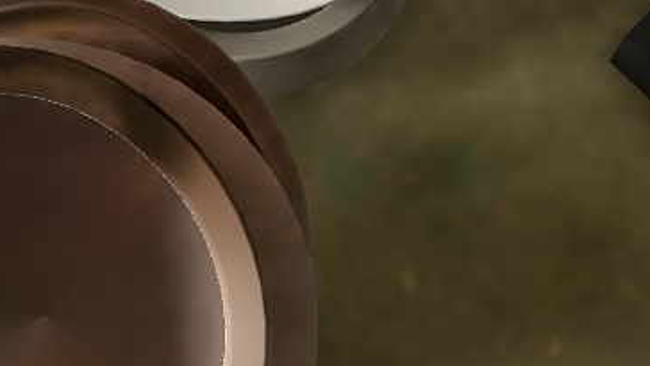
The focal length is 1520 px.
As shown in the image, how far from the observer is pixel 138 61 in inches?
13.25

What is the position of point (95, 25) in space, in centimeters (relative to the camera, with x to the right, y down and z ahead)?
(-5.2, -3.5, 34.4)

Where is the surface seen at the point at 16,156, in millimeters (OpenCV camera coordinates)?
(-72, -6, 357)

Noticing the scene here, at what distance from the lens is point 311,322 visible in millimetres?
335

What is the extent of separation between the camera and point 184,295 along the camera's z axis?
36.0 cm

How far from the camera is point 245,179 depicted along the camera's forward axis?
326 mm

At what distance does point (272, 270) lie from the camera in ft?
1.058

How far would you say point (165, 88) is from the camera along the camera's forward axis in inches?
12.98

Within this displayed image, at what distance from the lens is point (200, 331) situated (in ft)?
1.173

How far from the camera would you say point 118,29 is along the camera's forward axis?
0.344 meters

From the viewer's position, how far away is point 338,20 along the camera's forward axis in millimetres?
500
